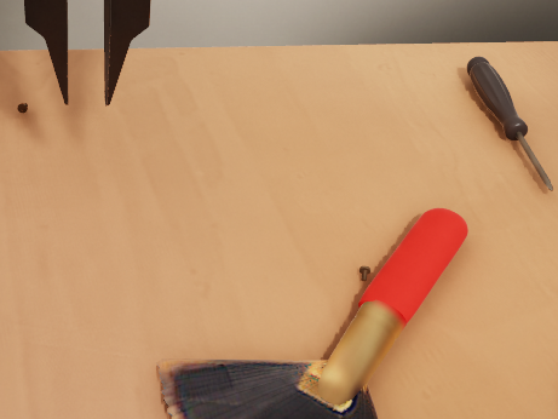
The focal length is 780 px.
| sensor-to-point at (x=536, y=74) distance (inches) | 17.4 |
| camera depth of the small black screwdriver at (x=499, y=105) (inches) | 15.1 |
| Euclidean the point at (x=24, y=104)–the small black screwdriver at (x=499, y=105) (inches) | 8.8 |
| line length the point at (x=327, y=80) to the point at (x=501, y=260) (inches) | 5.6 |
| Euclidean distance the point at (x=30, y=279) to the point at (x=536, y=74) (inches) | 12.2 |
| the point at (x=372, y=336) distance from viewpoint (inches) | 9.8 |
